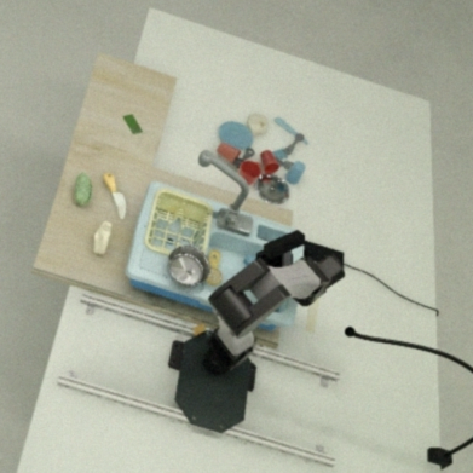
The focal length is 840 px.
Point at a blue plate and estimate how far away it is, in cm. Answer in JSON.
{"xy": [234, 131], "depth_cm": 228.8}
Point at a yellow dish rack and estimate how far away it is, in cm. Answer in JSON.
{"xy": [185, 209], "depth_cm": 198.5}
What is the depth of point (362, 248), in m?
2.169
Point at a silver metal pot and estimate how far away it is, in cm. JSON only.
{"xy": [185, 264], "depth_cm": 187.5}
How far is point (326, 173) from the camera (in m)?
2.288
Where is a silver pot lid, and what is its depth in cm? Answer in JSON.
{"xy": [264, 188], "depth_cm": 219.8}
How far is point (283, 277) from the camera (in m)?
1.555
